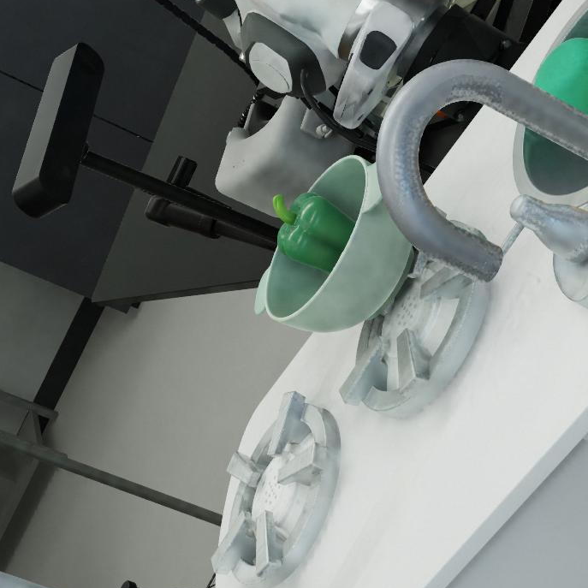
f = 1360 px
**Question:** Tell me the distance from the camera to the green pepper located at [312, 242]. I need it in centimeters. Roughly is fine.
**Answer:** 89 cm

**Question:** For this image, is the tap knob located at [553, 222] less than 30 cm away from the camera?
**Answer:** nope

**Question:** Depth reading at the tap spout located at [450, 238]? I need it in centimeters. Roughly is fine.
**Answer:** 63 cm

**Question:** If I'm looking through this camera, how far away is point [441, 560]? I need it in centimeters. Roughly is fine.
**Answer:** 75 cm

